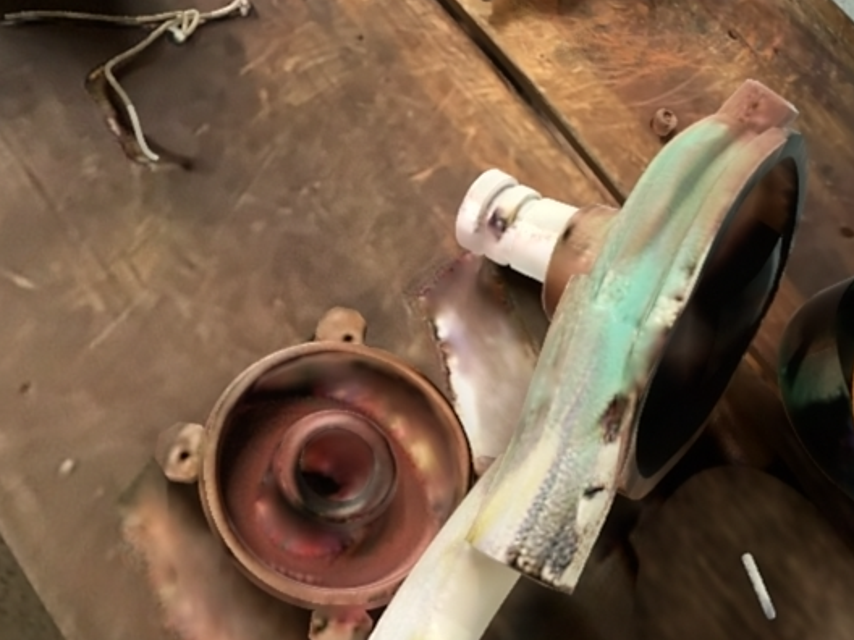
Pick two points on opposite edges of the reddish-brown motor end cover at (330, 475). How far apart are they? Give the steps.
True size ≈ 13.2 cm
Edges: (236, 567), (430, 379)
Size in the image = sqrt((430 - 236)^2 + (567 - 379)^2) = 270 px
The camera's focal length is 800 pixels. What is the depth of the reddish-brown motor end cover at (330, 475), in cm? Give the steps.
Distance from the camera = focal length * true size / size in the image = 800 * 13.2 / 270 = 39.1 cm
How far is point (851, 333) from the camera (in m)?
0.56
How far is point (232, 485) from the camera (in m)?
0.40
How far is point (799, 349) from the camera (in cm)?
49.4
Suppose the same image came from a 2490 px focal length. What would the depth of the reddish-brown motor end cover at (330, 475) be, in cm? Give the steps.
Distance from the camera = focal length * true size / size in the image = 2490 * 13.2 / 270 = 121.7 cm
